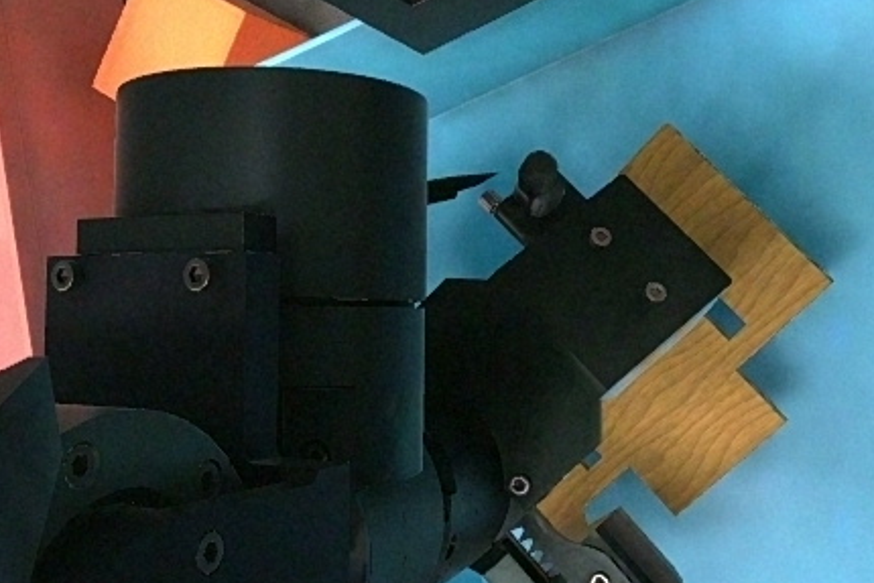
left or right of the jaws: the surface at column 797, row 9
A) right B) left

A)

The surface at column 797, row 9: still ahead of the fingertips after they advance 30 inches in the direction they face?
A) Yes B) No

B)

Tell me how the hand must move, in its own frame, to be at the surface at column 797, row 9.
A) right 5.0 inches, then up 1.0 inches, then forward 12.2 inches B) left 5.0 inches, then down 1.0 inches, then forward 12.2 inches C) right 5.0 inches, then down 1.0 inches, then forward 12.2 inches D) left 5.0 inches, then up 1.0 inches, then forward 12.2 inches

C)

